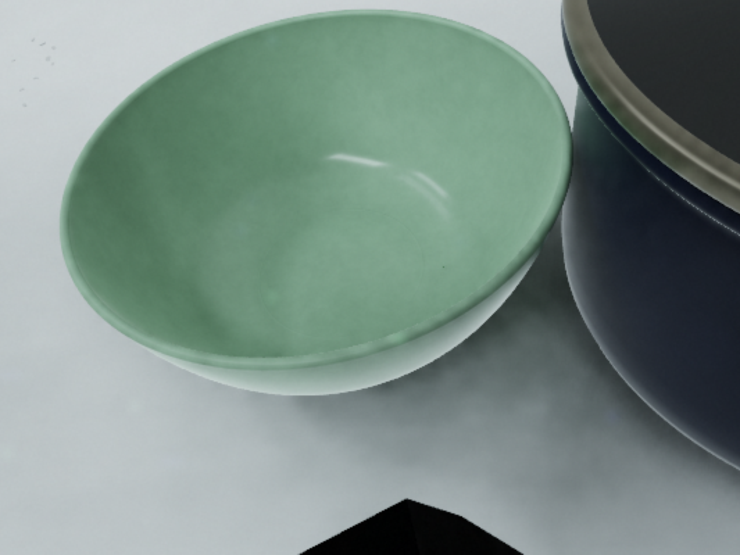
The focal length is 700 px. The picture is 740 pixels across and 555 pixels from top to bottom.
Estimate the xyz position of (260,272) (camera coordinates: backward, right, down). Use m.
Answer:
(-0.215, -0.034, -0.001)

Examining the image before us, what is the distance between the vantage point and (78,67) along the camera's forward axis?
32.6cm

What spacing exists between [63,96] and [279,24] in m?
0.146

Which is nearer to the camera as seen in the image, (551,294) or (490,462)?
(490,462)

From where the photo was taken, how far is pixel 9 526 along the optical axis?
0.184 metres

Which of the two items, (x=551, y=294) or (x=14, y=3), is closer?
(x=551, y=294)

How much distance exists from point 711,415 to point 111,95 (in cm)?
26.7

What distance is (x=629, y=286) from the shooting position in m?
0.151

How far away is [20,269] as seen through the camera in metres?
0.246

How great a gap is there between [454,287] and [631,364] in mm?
52

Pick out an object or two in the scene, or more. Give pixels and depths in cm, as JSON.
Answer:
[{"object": "green bowl", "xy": [256, 183], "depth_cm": 23.0}]

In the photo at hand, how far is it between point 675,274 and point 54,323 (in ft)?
0.611

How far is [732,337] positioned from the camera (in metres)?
0.131

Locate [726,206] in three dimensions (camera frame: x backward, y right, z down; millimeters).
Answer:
(-106, 54, -11)

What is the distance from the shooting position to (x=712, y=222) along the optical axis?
11.8 centimetres

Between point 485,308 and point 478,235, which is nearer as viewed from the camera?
point 485,308

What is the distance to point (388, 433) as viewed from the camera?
7.34 inches

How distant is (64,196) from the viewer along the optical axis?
0.176 metres
